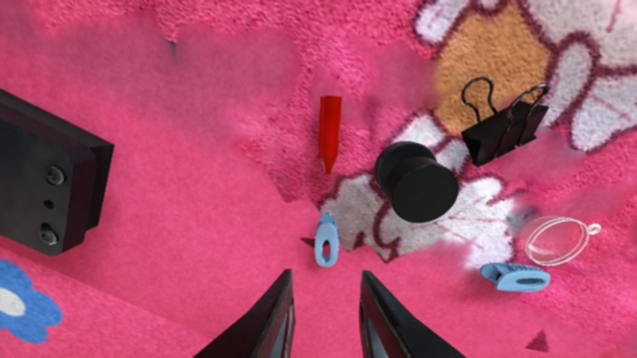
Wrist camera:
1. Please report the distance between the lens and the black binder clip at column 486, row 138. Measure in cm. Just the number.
9.1
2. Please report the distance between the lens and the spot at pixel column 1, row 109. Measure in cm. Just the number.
9.5
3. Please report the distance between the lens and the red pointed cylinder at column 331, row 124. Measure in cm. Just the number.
9.9
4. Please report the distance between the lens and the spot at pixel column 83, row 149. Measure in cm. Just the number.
10.0
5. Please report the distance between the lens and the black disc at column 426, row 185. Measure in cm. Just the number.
9.2
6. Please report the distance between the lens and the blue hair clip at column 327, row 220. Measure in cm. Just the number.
12.1
